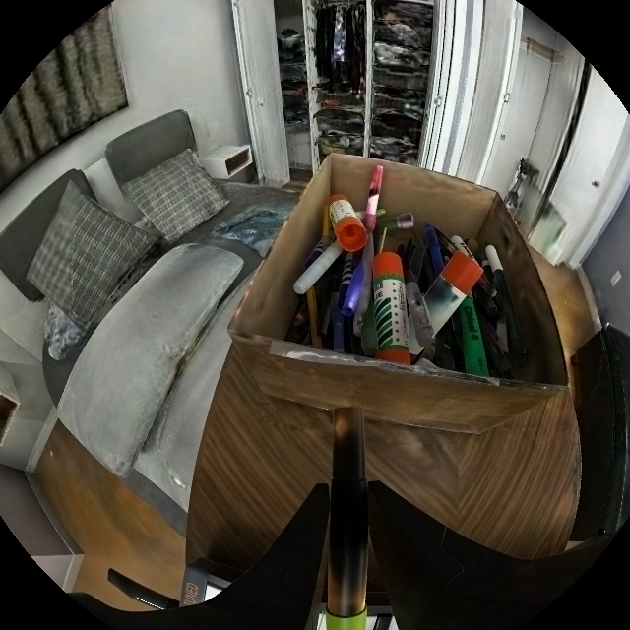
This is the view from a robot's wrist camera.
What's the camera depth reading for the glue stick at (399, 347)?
Approximately 17.0 centimeters.
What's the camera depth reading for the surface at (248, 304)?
Approximately 13.4 centimeters.
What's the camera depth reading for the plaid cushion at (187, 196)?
Approximately 108.9 centimeters.
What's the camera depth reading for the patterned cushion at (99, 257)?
Approximately 73.2 centimeters.
